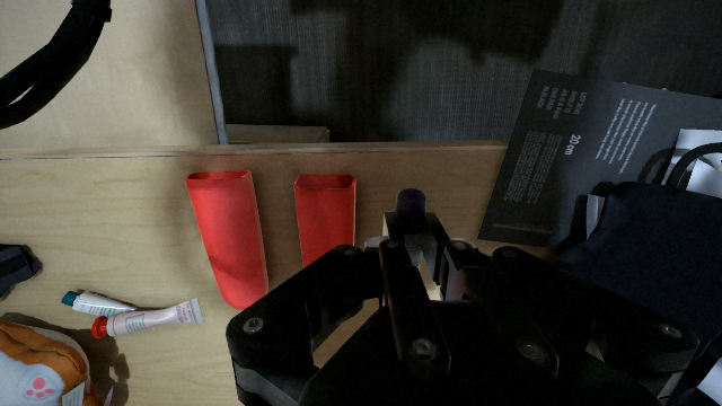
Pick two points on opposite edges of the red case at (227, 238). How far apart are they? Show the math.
True size ≈ 4.2 cm
Opposite edges: (204, 244), (261, 230)
Apparent size = sqrt((261 - 204)^2 + (244 - 230)^2) = 59 px
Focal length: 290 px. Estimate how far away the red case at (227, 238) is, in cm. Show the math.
Depth = focal length * true size / apparent size = 290 * 4.2 / 59 = 20.6 cm
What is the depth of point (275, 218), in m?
0.230
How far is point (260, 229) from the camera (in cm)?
22.5
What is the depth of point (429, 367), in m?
0.065
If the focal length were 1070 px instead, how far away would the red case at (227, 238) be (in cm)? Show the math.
Depth = focal length * true size / apparent size = 1070 * 4.2 / 59 = 76.2 cm
